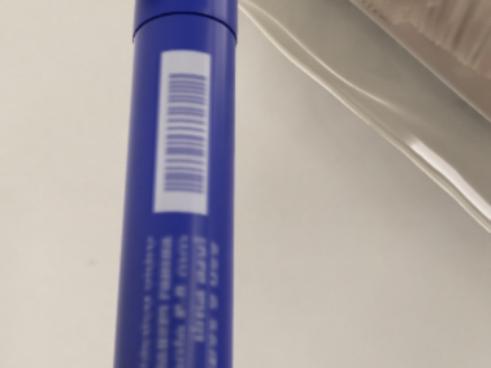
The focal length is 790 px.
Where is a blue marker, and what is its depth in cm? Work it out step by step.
Pixel: (198, 155)
Opposite edges: (118, 290), (233, 295)
Size in the image = √((233 − 118)² + (295 − 290)²) = 115 px
Real size ≈ 1.6 cm
Distance = focal length × real size / size in the image = 790 × 1.6 / 115 = 11.0 cm
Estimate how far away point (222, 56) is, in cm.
12.2
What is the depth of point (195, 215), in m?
0.111
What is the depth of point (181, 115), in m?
0.115
